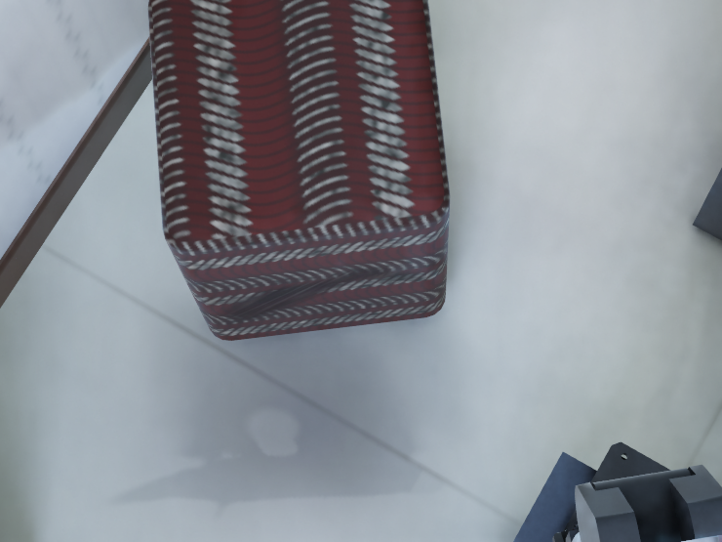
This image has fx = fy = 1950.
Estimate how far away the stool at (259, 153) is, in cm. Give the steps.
True size ~ 27.3 cm
Edge pixels: (158, 165), (442, 133)
Size in pixels = sqrt((442 - 158)**2 + (165 - 133)**2) = 286 px
Distance = focal length * true size / size in pixels = 1950 * 27.3 / 286 = 186.1 cm
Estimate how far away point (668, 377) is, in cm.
227.3
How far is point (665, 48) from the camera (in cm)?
239.3
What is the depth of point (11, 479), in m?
2.23
